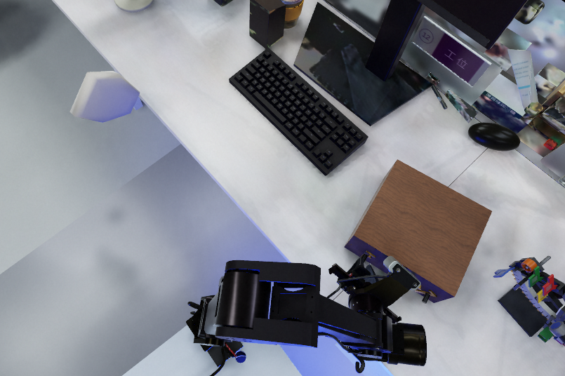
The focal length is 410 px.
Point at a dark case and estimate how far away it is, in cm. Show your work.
Location: (264, 22)
Edges: (249, 19), (284, 20)
Apparent span = sqrt((284 - 249)^2 + (20 - 19)^2) = 35 px
Actual span: about 9.5 cm
Depth = focal length * actual span / apparent span = 410 * 9.5 / 35 = 111.3 cm
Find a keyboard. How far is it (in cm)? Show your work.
Location: (304, 121)
Edges: (248, 63), (348, 157)
Apparent span = sqrt((348 - 248)^2 + (157 - 63)^2) = 137 px
Actual span: about 35.9 cm
Depth = focal length * actual span / apparent span = 410 * 35.9 / 137 = 107.4 cm
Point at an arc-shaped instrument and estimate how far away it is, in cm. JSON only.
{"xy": [523, 271], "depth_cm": 77.2}
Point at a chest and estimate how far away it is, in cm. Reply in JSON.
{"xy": [421, 230], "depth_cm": 81.2}
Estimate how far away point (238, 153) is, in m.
0.99
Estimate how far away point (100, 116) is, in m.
0.97
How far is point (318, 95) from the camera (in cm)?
103.0
